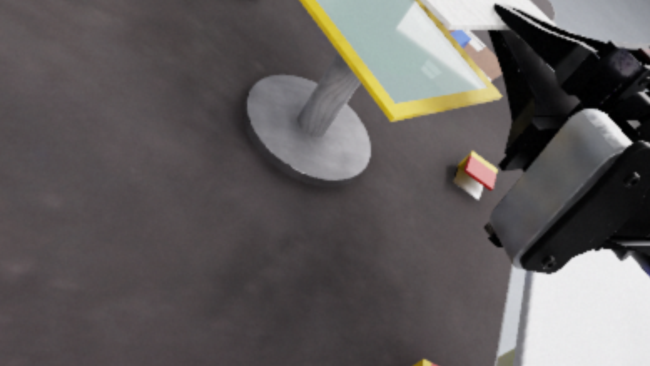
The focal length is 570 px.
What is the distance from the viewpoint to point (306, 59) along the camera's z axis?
18.25 inches

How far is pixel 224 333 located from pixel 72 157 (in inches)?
4.88

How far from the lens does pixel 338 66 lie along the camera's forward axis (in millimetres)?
356

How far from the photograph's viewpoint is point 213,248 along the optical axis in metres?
0.311

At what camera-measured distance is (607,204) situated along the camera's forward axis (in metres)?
0.198

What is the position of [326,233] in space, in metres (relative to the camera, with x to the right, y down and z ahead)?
(0.001, 0.032, 0.358)

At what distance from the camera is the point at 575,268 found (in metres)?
0.443

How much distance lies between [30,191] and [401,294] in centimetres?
21.7

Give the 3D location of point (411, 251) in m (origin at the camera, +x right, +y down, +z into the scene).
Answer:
(0.059, 0.047, 0.384)

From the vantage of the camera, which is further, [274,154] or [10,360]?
[274,154]

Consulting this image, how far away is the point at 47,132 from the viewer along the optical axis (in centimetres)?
30.7

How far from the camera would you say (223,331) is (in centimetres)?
28.3

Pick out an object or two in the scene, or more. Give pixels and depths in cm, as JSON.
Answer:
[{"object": "pane", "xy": [375, 4], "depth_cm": 34.4}, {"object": "stand", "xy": [319, 122], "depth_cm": 38.3}]

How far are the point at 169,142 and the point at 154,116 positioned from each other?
0.070 feet

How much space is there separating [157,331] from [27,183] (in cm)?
9.9

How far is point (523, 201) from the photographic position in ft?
0.719

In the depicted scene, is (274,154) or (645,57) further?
(274,154)

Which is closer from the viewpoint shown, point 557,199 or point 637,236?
point 557,199
